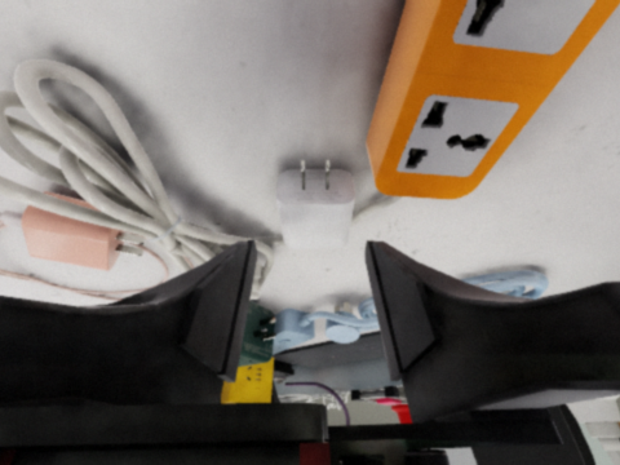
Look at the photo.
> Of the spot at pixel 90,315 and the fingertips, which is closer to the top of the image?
the fingertips
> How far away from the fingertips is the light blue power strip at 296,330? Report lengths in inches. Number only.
8.0
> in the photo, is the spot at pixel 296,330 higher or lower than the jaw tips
lower
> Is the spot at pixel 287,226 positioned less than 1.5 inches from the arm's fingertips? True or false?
true
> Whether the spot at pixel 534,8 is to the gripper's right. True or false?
true
